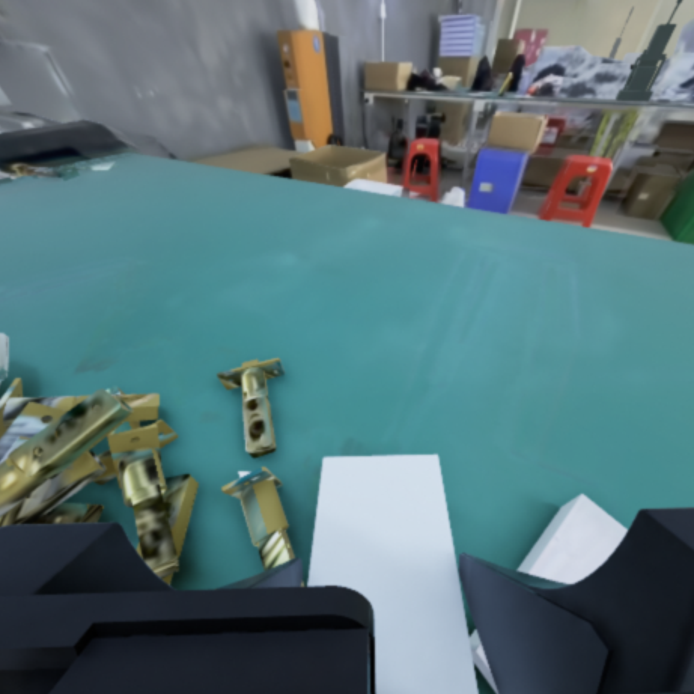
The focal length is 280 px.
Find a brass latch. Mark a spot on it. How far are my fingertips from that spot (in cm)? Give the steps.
Where the fingertips would meet: pixel (381, 563), depth ~ 13.4 cm
Brass latch: pixel (140, 477), depth ~ 18.1 cm
Forward = object depth - fingertip depth = 18.1 - 13.4 = 4.7 cm
Right of the fingertips ~ -15.5 cm
Down from the fingertips ~ -2.0 cm
Total distance = sqrt(forward**2 + right**2 + down**2) = sqrt(4.7**2 + (-15.5)**2 + (-2.0)**2) = 16.3 cm
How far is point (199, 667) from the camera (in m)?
0.027
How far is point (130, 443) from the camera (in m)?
0.189
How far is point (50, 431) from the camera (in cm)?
16.3
